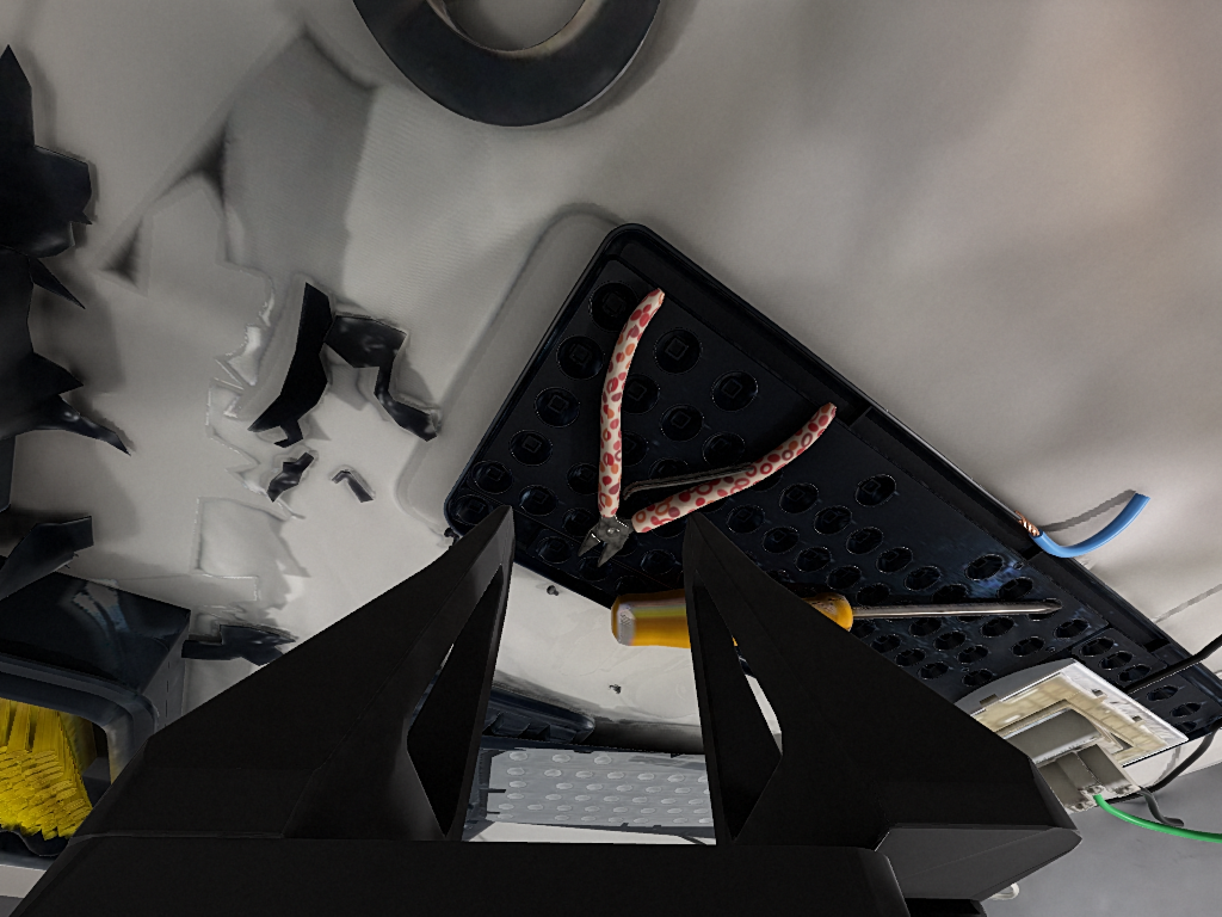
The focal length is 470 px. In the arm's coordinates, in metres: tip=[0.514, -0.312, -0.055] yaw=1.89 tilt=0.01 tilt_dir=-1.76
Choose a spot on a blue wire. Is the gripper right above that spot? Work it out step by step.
Blue wire: at (1048, 545)
Going straight down, the gripper lands at: (602, 439)
Error right in the image ≈ 0.176 m
Error up in the image ≈ -0.041 m
Image right, in the arm's axes = (cos(yaw), sin(yaw)) = (cos(1.89), sin(1.89)) = (-0.314, 0.949)
Image up, in the arm's axes = (-sin(yaw), cos(yaw)) = (-0.949, -0.314)
Move = error right * image right + error up * image up = 0.176 * (-0.314, 0.949) + (-0.041) * (-0.949, -0.314) = (-0.016, 0.180) m
Target = tip + move = (0.514, -0.312) + (-0.016, 0.180) = (0.498, -0.132) m
Length of the move = sqrt((-0.016)^2 + 0.180^2) = 0.181 m
Lined up (within 0.02 m)? 0.181 >= 0.02, so no
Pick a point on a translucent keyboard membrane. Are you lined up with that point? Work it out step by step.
Translucent keyboard membrane: at (674, 800)
Going straight down, the gripper lands at: (602, 439)
Error right in the image ≈ 0.057 m
Error up in the image ≈ -0.277 m
Image right, in the arm's axes = (cos(yaw), sin(yaw)) = (cos(1.89), sin(1.89)) = (-0.314, 0.949)
Image up, in the arm's axes = (-sin(yaw), cos(yaw)) = (-0.949, -0.314)
Move = error right * image right + error up * image up = 0.057 * (-0.314, 0.949) + (-0.277) * (-0.949, -0.314) = (0.245, 0.141) m
Target = tip + move = (0.514, -0.312) + (0.245, 0.141) = (0.759, -0.171) m
Length of the move = sqrt(0.245^2 + 0.141^2) = 0.283 m
Lined up (within 0.02 m)? 0.283 >= 0.02, so no
